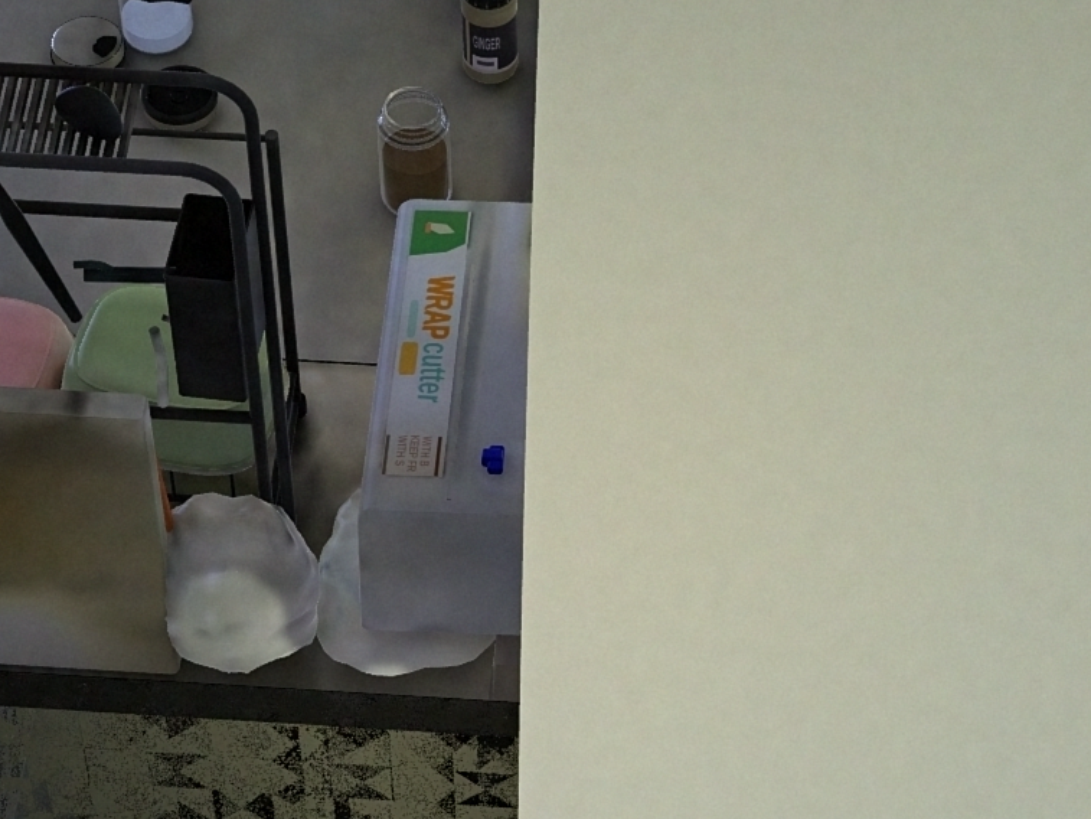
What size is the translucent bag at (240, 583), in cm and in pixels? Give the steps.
Physical size: about 9.8 cm
Edge pixels: (165, 582), (319, 585)
Size in pixels = sqrt((319 - 165)^2 + (585 - 582)^2) = 154 px
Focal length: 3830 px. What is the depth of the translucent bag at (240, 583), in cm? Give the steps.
Distance from the camera = focal length * physical size / size in pixels = 3830 * 9.8 / 154 = 243.7 cm
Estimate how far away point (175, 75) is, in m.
2.222
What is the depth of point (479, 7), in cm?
275.3
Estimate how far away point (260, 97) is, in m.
2.803
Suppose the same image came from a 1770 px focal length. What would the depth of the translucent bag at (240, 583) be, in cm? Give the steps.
Distance from the camera = focal length * physical size / size in pixels = 1770 * 9.8 / 154 = 112.6 cm
